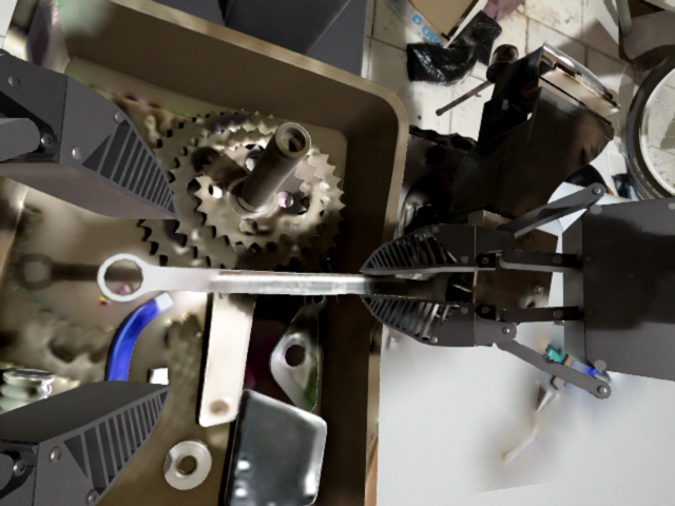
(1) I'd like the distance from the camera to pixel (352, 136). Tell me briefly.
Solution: Depth: 0.462 m.
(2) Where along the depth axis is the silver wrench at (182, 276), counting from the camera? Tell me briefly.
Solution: The camera is 0.229 m from the silver wrench at (182, 276).
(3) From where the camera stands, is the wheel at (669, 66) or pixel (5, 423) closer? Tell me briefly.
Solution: Going with pixel (5, 423).
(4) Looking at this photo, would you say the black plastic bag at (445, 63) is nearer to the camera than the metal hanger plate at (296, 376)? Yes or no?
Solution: No.
